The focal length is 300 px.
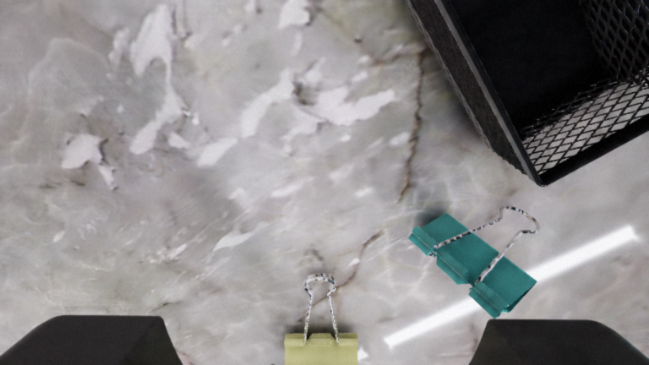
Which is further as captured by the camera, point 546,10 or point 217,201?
point 217,201

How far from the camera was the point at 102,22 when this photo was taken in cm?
11.8

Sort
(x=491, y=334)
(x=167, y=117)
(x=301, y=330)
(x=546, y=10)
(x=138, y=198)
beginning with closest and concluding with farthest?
(x=491, y=334) < (x=546, y=10) < (x=167, y=117) < (x=138, y=198) < (x=301, y=330)

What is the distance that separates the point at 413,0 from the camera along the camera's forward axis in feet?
0.335

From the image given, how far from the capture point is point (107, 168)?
0.488 feet

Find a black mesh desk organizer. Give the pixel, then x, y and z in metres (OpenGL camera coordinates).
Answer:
(498, 73), at (0.073, 0.046, -0.125)

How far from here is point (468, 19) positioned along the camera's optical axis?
11.5cm

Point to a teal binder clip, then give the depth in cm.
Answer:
(484, 262), 13.5 cm

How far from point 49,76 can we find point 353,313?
205 mm

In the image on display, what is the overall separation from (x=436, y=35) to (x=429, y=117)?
1.55 inches

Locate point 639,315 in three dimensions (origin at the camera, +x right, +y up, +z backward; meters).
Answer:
(0.212, -0.090, -0.199)

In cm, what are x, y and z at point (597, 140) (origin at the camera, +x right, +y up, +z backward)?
(13.0, 2.0, -14.1)

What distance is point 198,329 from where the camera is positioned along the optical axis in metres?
0.207

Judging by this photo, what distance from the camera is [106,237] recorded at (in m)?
0.169

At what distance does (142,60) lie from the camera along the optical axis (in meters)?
0.125

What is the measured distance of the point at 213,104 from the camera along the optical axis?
13.4 cm

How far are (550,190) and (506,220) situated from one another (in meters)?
0.026

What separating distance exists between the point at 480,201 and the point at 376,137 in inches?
2.69

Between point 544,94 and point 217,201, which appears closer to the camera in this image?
point 544,94
